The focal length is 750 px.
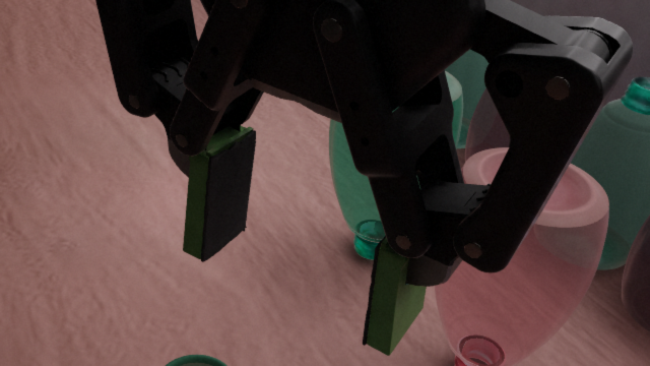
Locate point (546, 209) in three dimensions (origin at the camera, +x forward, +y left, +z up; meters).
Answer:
(0.357, -0.105, -0.013)

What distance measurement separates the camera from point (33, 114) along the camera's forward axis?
0.64 metres

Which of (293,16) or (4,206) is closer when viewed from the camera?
(293,16)

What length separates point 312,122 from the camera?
690 mm

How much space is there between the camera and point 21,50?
2.446 feet

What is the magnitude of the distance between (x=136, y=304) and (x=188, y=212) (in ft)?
0.81

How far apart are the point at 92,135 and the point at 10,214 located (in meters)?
0.12

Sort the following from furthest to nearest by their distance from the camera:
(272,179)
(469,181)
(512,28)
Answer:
1. (272,179)
2. (469,181)
3. (512,28)

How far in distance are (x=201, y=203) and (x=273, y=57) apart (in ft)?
0.20

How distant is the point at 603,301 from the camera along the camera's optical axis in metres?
0.52

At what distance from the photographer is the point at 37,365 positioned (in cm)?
41.1

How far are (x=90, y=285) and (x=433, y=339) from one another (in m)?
0.22

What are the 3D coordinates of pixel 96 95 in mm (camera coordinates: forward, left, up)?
(685, 207, 80)

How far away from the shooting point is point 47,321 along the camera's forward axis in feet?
1.44

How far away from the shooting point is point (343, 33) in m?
0.16

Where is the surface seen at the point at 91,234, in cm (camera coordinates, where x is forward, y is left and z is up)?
(51.3, 15.9, -3.5)

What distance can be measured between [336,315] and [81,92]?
13.93 inches

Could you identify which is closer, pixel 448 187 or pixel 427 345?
pixel 448 187

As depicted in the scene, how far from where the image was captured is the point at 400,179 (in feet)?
0.59

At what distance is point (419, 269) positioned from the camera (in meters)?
0.20

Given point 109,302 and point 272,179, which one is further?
point 272,179

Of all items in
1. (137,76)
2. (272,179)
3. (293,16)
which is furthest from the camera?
(272,179)

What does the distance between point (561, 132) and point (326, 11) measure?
56 mm
